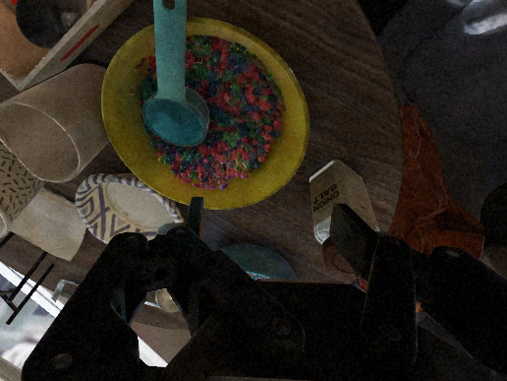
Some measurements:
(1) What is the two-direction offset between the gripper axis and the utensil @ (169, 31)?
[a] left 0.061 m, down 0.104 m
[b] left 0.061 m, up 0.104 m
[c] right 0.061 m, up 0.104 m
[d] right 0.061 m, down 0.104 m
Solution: b
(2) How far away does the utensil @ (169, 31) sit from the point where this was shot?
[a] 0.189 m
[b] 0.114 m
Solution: a
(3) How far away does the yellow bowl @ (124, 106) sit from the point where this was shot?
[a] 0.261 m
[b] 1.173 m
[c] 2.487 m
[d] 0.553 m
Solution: a
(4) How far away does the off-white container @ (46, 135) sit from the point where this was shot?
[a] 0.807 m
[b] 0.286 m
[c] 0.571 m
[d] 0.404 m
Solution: b
